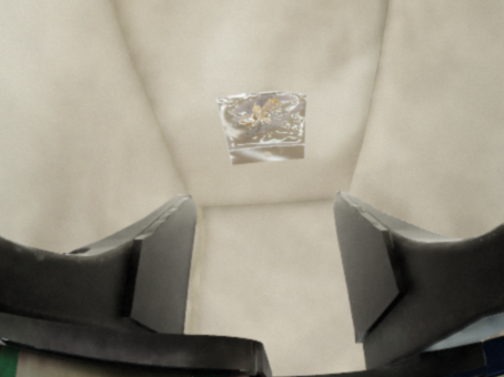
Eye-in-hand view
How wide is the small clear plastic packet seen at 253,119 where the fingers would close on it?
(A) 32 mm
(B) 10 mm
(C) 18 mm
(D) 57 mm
(D) 57 mm
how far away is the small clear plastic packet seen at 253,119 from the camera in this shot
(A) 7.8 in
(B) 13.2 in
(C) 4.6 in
(A) 7.8 in
